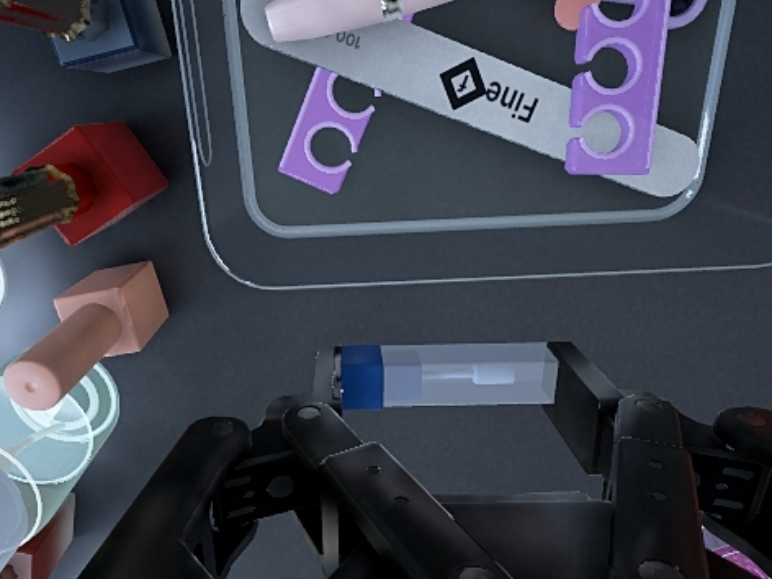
Q: Sideways, where's the red nail polish bottle near (107, 146) compared to the fingertips?
A: Left by 10.9 cm.
Q: Should the TCP slide left or right to align with the blue nail polish bottle near (131, 33)?
A: Left.
Q: Give the along-axis distance from the fingertip plane to the purple toe separator near (596, 28).
A: 5.3 cm.
Q: Report the distance the red nail polish bottle near (107, 146) lies ahead of the fingertips along the gripper's heading.
A: 3.8 cm.
Q: do i go right to grab the purple toe separator near (596, 28)? Yes or no?
A: Yes.
Q: As the gripper's camera sees it, which way, up or down, to aim at the purple toe separator near (596, 28)?
A: Up.
Q: On the wrist camera, does the arm need to shift up or down to be pointed dead at the red nail polish bottle near (107, 146)?
A: Up.
Q: Along the gripper frame's vertical axis, how far is the blue nail polish bottle near (131, 33) from where the gripper points?
A: Up by 9.5 cm.
